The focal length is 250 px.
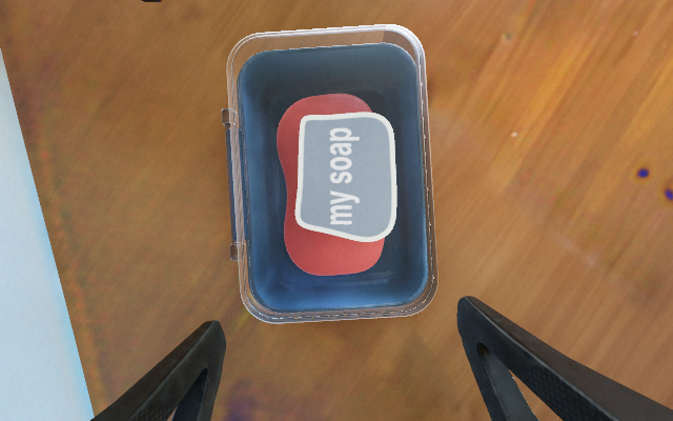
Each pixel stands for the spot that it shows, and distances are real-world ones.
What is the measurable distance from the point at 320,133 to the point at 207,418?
104 mm

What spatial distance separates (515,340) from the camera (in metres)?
0.07

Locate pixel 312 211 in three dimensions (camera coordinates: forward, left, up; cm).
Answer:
(9.5, 0.9, 0.0)

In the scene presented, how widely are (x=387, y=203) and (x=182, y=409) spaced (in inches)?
3.74

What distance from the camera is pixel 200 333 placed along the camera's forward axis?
8.3 cm

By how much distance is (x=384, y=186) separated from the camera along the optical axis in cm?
9.5

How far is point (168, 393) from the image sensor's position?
6.3cm

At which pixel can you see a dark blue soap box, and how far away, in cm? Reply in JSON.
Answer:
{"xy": [309, 119], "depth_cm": 9.5}

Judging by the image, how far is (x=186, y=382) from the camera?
0.07m

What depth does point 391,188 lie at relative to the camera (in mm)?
94

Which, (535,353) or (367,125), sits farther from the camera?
(367,125)

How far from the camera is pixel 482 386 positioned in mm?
84

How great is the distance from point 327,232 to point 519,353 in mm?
67

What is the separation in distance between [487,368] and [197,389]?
0.10 meters

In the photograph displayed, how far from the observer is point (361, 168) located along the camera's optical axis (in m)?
0.10

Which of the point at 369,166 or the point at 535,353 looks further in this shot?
the point at 369,166

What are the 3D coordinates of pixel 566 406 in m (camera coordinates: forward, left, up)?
(0.054, -0.050, -0.043)
